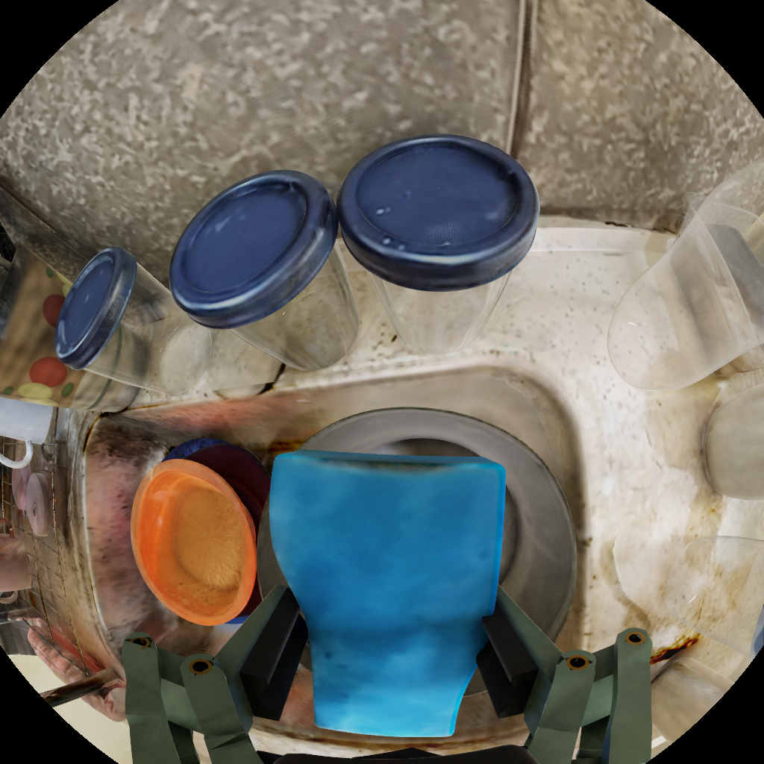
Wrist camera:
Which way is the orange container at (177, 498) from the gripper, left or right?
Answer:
left
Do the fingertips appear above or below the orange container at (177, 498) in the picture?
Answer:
below
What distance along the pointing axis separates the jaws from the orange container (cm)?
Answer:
18.3 centimeters
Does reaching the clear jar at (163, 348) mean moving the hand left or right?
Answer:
left
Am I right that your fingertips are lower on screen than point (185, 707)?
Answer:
no
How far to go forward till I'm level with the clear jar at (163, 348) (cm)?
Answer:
5.8 centimeters
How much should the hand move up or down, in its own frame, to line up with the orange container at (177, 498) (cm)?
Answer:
down 2.2 centimeters
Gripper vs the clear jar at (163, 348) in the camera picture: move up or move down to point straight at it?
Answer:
up
